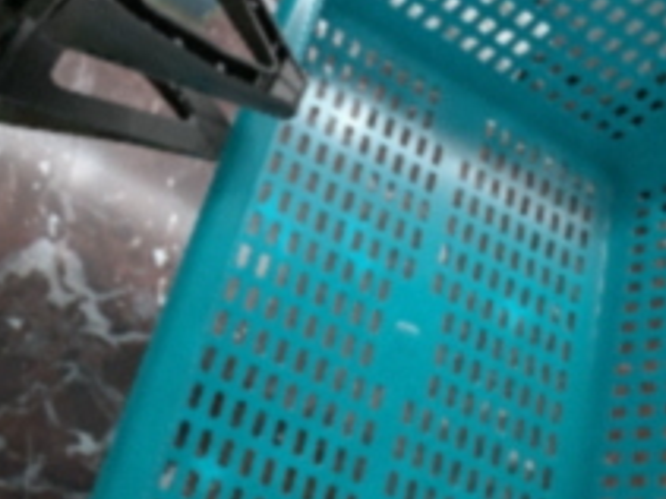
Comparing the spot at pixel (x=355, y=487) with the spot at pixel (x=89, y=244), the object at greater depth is the spot at pixel (x=89, y=244).
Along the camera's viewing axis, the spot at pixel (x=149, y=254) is 58.8 cm out.
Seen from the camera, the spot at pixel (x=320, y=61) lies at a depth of 46.7 cm.
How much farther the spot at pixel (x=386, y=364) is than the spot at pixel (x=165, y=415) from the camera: 16.4 cm.
